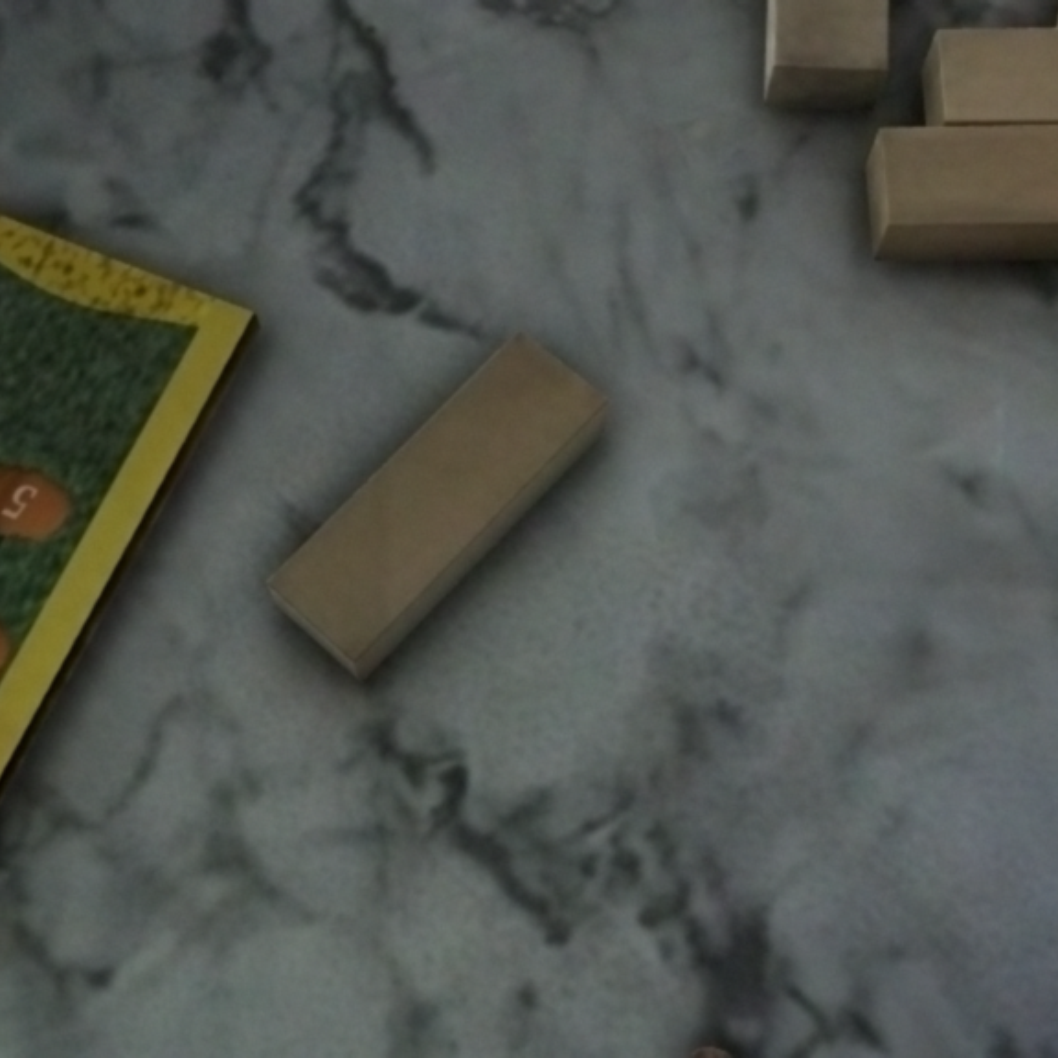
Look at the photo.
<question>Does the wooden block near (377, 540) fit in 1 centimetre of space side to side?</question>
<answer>no</answer>
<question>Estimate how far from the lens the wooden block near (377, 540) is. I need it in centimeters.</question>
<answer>I'd estimate 30.2 centimetres.</answer>
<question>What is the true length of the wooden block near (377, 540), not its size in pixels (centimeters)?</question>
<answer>It measures roughly 7.7 centimetres.</answer>
